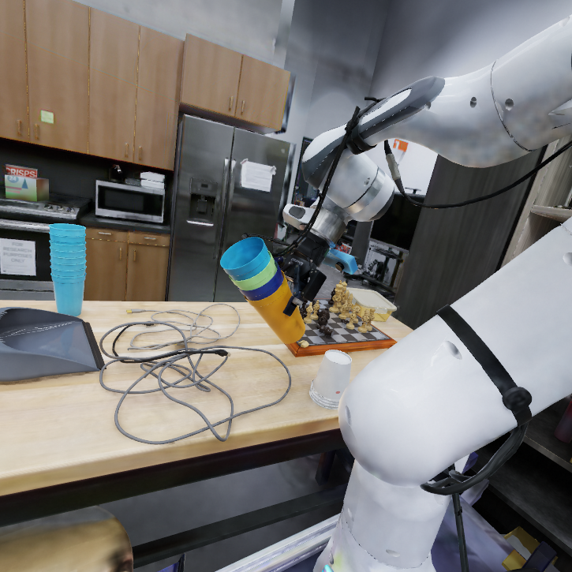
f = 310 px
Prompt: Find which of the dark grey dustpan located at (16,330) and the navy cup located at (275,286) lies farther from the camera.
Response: dark grey dustpan

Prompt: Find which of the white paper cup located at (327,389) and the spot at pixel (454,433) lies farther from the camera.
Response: white paper cup located at (327,389)

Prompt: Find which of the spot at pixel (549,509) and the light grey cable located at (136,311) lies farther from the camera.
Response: spot at pixel (549,509)

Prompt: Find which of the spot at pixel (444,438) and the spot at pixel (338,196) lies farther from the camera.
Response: spot at pixel (338,196)

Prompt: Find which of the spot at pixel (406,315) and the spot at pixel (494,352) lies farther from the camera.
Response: spot at pixel (406,315)

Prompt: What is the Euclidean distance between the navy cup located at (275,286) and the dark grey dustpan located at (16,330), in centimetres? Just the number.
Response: 61.9

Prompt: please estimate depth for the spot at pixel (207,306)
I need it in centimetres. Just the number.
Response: 105.1

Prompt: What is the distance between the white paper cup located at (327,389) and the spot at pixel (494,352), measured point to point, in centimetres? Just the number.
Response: 44.8

